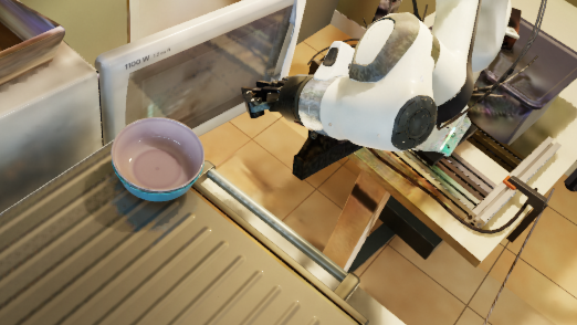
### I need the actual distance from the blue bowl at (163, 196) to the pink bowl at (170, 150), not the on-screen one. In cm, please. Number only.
8.8

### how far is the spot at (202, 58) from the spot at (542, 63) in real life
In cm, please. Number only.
95.3

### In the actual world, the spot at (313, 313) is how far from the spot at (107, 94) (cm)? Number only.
44.2

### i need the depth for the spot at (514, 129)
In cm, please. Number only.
143.6

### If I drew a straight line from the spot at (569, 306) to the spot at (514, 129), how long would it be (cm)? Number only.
112.4

